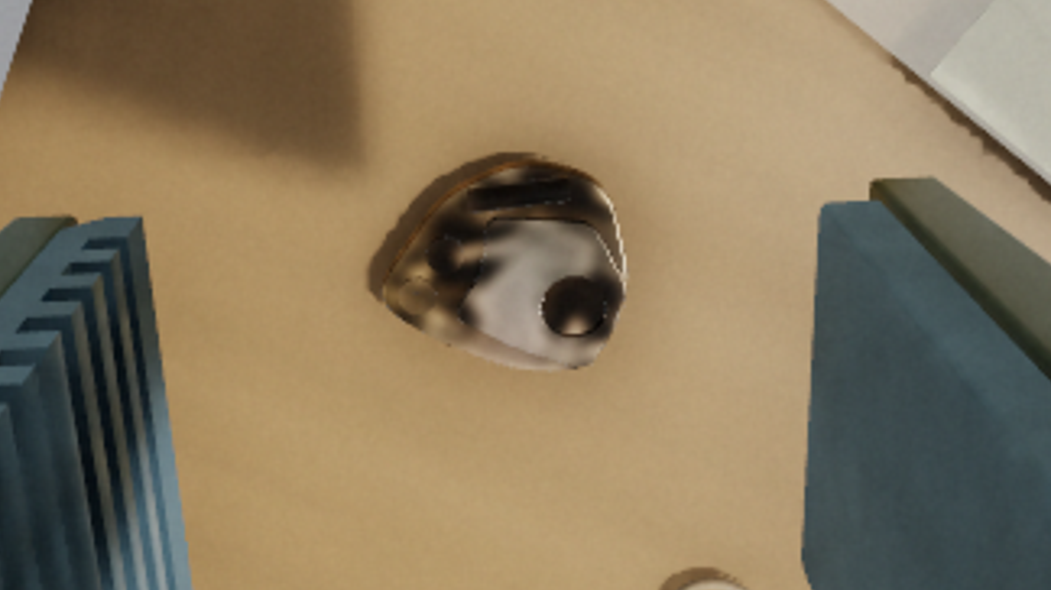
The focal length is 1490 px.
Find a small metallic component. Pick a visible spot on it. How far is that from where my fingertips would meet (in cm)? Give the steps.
Where the fingertips would meet: pixel (479, 404), depth ≈ 8.5 cm
Small metallic component: pixel (540, 299), depth ≈ 13.1 cm
Ahead = object depth − fingertip depth = 13.1 − 8.5 = 4.6 cm
Right of the fingertips ≈ 0.6 cm
Down from the fingertips ≈ -0.9 cm
Distance = √(ahead² + right² + down²) = √(4.6² + 0.6² + (-0.9)²) = 4.7 cm
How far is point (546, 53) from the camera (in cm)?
12.7
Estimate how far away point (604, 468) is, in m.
0.142
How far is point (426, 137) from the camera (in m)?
0.130
